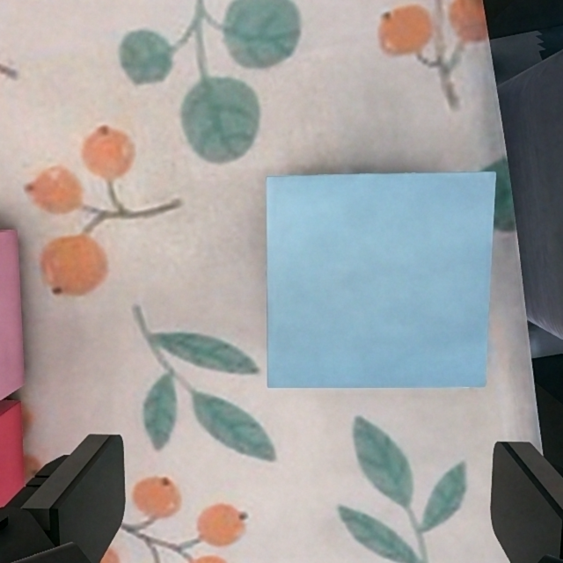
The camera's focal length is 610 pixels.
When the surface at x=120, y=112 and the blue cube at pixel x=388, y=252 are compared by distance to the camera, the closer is the blue cube at pixel x=388, y=252.
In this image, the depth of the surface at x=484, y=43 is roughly 24.6 cm.
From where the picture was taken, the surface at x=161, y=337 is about 27.0 cm away.
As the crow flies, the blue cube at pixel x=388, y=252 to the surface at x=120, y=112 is 13.5 cm.
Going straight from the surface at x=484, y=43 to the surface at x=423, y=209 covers 10.1 cm.
